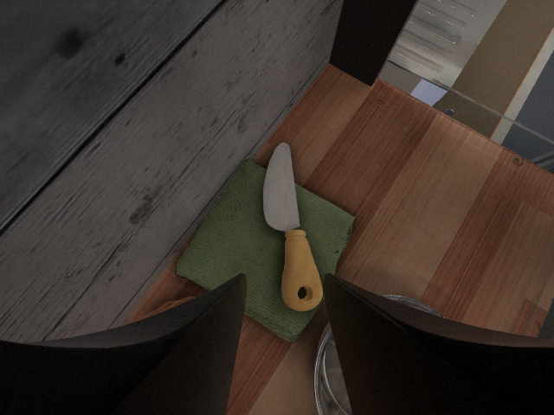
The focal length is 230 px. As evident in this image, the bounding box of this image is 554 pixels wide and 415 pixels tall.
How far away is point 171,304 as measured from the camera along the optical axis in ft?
0.52

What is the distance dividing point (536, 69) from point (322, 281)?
1.343 ft

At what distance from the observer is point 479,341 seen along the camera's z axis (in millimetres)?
34

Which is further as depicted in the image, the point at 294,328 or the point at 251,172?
the point at 251,172

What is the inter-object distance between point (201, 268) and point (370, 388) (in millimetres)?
136

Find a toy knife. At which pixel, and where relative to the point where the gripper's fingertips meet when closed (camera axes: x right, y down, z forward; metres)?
(277, 217), offset (-0.004, -0.029, 0.055)

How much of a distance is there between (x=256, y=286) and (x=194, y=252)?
5.3cm

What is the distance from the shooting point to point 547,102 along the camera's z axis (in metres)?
0.79

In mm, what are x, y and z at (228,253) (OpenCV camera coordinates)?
(-37, 35, 173)

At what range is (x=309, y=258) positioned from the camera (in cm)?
15.8

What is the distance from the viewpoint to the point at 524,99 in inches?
11.56

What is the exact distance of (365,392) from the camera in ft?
0.22

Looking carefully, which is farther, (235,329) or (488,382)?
(235,329)

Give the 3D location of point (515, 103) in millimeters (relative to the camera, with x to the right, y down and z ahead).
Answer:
(302, -132, 293)

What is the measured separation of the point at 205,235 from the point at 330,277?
0.11m

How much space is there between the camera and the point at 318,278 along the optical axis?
15.5cm

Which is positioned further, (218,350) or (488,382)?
(218,350)

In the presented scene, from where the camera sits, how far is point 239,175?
18.5cm
